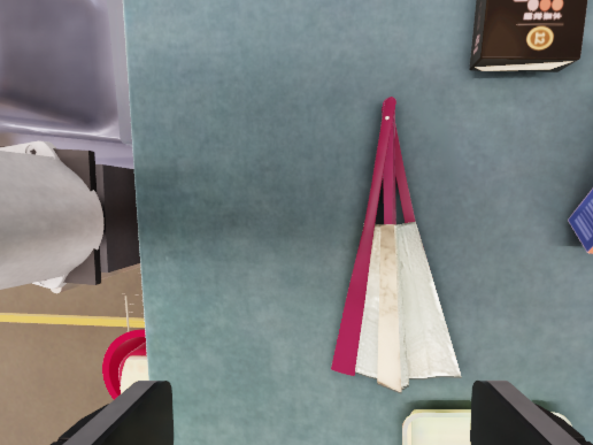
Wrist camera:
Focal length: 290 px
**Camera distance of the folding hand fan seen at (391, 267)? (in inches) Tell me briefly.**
12.0 inches from the camera.

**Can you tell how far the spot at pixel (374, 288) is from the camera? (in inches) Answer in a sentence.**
The camera is 12.6 inches from the spot at pixel (374, 288).

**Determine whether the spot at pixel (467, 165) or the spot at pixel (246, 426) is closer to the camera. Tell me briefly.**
The spot at pixel (467, 165), I think.

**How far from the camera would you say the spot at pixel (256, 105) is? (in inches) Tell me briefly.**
13.7 inches or so.

